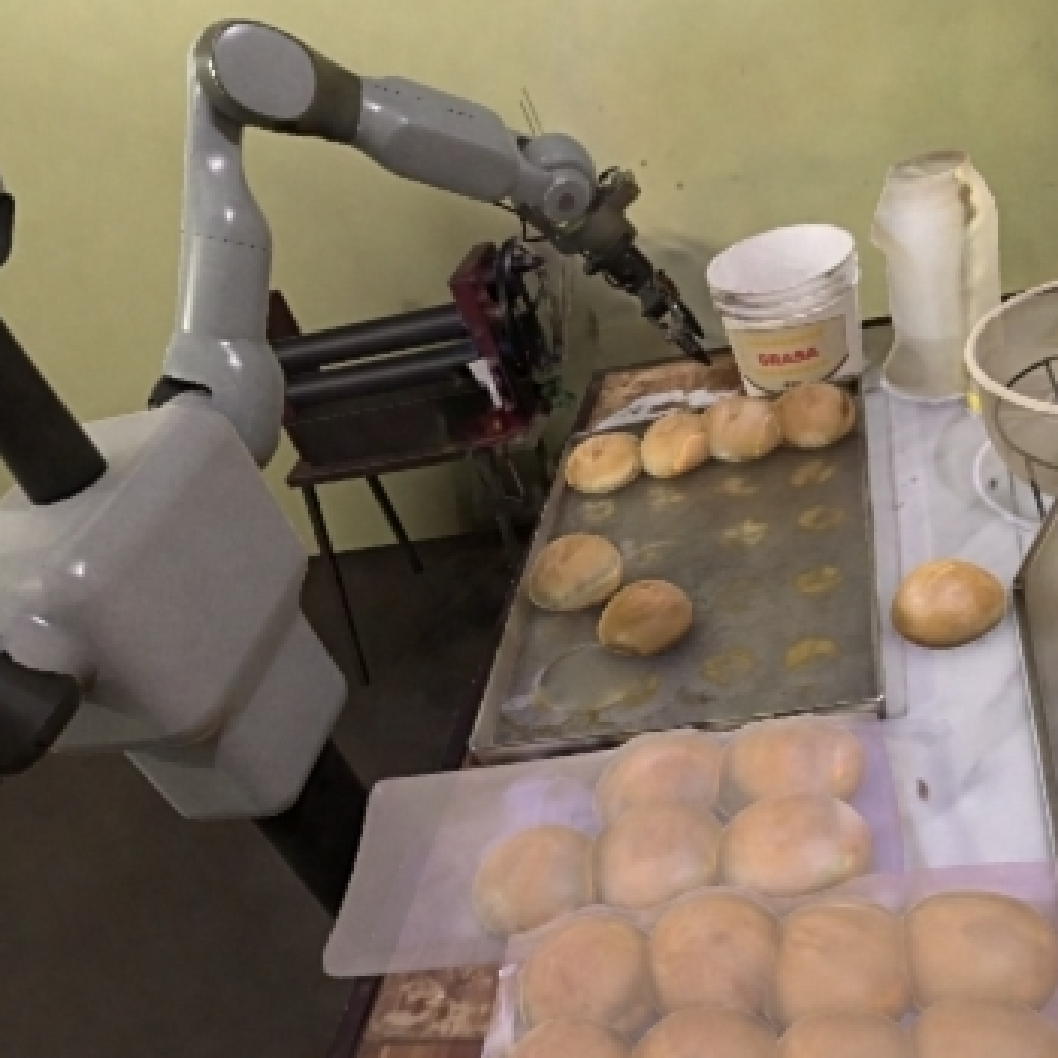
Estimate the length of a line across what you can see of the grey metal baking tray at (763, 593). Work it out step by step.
True span: about 45.8 cm
Opposite edges: (517, 588), (875, 544)
Span in pixels = sqrt((875 - 517)^2 + (588 - 544)^2) = 361 px
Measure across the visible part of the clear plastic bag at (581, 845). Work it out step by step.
True span: about 54.8 cm
Opposite edges: (347, 888), (894, 788)
Span in pixels = sqrt((894 - 347)^2 + (888 - 788)^2) = 556 px
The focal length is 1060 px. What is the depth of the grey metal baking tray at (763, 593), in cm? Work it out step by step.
Distance from the camera = focal length * true span / span in pixels = 1060 * 45.8 / 361 = 134.5 cm
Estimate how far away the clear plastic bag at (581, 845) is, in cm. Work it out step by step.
Distance from the camera = focal length * true span / span in pixels = 1060 * 54.8 / 556 = 104.5 cm
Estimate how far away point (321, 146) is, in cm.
265.6
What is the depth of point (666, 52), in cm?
240.5
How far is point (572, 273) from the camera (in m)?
2.67
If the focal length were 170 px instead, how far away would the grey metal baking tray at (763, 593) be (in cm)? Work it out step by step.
Distance from the camera = focal length * true span / span in pixels = 170 * 45.8 / 361 = 21.6 cm
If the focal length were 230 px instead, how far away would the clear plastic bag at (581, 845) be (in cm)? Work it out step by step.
Distance from the camera = focal length * true span / span in pixels = 230 * 54.8 / 556 = 22.7 cm
